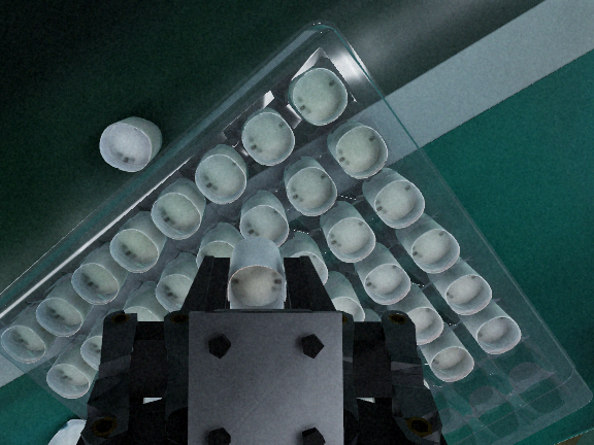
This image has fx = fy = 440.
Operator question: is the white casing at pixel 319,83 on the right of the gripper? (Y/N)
Y
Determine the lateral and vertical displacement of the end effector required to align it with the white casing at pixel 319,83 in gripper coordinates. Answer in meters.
0.036 right; 0.086 up
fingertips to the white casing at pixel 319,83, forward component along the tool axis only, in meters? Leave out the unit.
0.073
